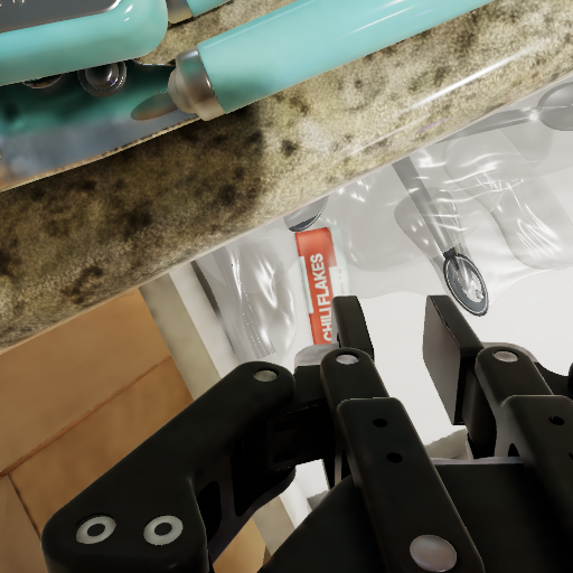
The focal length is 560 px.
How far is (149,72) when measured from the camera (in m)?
0.170

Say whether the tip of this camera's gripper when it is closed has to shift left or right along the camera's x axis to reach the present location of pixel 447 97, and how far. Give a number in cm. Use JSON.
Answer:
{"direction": "right", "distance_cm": 2.0}

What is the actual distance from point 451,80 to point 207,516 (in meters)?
0.148

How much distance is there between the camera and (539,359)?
0.305 m

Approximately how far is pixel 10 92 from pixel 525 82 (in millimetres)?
164

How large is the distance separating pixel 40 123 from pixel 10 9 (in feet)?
0.130

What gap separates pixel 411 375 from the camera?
1.013 feet

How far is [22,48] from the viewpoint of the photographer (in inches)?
5.53

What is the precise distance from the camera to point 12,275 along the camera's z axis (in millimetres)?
189

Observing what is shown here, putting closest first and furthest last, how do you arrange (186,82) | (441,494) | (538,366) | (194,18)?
(441,494)
(538,366)
(186,82)
(194,18)

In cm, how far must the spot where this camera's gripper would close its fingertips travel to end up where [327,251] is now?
13.7

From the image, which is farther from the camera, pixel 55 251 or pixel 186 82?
pixel 55 251

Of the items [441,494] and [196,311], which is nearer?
[441,494]

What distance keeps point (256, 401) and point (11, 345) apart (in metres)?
0.133

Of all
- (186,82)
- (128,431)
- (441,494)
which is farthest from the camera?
(128,431)

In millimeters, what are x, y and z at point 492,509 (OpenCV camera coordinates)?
(31, 34, 85)

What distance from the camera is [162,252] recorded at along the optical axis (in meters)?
0.190

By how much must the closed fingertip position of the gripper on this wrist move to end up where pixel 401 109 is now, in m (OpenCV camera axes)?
(0.006, -0.069, 0.009)

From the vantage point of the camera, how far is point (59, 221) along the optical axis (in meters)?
0.187

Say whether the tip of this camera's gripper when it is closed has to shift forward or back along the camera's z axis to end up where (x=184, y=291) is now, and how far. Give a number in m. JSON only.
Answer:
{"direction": "forward", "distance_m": 0.099}

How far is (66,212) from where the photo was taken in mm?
187

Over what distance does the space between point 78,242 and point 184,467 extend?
11.7 cm

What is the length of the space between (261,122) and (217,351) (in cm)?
13.1

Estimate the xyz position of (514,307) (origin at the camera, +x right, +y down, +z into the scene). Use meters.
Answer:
(0.124, 0.011, 0.304)

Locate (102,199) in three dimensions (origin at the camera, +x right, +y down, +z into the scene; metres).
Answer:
(-0.061, -0.029, 0.186)

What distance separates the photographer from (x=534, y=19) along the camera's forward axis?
17.5 cm
